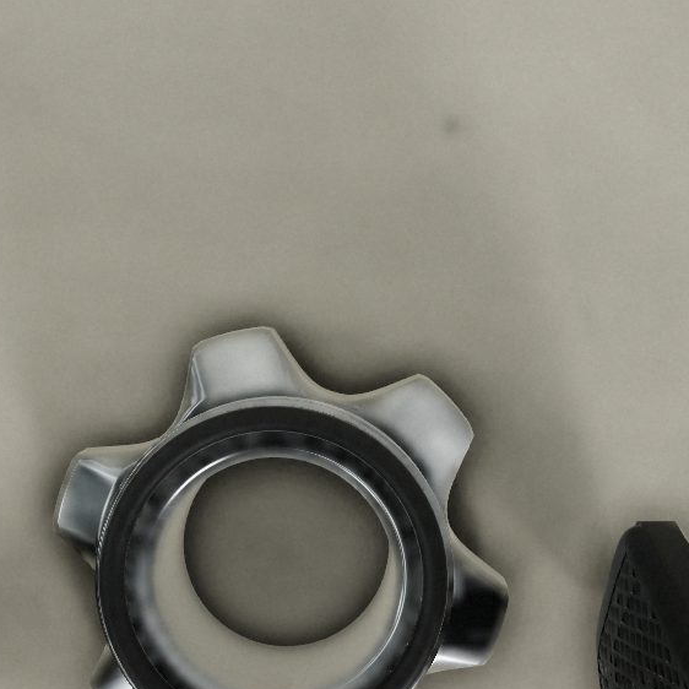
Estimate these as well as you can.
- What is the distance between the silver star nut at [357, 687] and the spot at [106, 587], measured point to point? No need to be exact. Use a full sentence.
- The silver star nut at [357, 687] and the spot at [106, 587] are 3 centimeters apart.
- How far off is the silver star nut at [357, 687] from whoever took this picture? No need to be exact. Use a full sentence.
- Along the camera's viewing axis, the silver star nut at [357, 687] is 10 centimeters out.
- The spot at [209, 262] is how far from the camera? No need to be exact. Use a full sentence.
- From where the picture was taken, the spot at [209, 262] is about 11 centimeters away.
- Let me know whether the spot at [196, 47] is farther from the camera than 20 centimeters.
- no
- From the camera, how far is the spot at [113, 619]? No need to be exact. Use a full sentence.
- From the lens, the spot at [113, 619] is about 9 centimeters away.
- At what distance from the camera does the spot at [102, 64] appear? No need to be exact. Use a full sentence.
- The spot at [102, 64] is at a depth of 11 centimeters.
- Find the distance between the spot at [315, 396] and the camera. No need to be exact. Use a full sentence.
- The estimated depth of the spot at [315, 396] from the camera is 10 centimeters.
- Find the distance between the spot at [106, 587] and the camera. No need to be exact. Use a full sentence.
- The estimated depth of the spot at [106, 587] from the camera is 10 centimeters.
